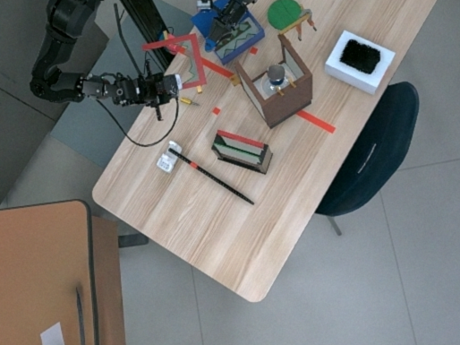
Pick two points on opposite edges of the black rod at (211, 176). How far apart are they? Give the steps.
Real size ≈ 29.6 cm
Edges: (168, 148), (254, 204)
Size in pixels = sqrt((254 - 168)^2 + (204 - 148)^2) = 103 px
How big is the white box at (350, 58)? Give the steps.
Real size ≈ 15.6 cm
Edges: (333, 50), (384, 74)
Size in pixels = sqrt((384 - 333)^2 + (74 - 50)^2) = 56 px
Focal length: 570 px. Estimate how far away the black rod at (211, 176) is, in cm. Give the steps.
Depth = focal length * real size / size in pixels = 570 * 29.6 / 103 = 163.8 cm
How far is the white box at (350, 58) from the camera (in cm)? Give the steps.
Depth = focal length * real size / size in pixels = 570 * 15.6 / 56 = 158.8 cm
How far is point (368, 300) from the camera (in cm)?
217.9
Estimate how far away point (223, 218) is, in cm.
163.7
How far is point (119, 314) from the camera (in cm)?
186.5
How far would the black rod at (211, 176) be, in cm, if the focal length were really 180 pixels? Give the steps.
Depth = focal length * real size / size in pixels = 180 * 29.6 / 103 = 51.7 cm
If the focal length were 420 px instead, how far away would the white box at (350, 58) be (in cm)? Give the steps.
Depth = focal length * real size / size in pixels = 420 * 15.6 / 56 = 117.0 cm
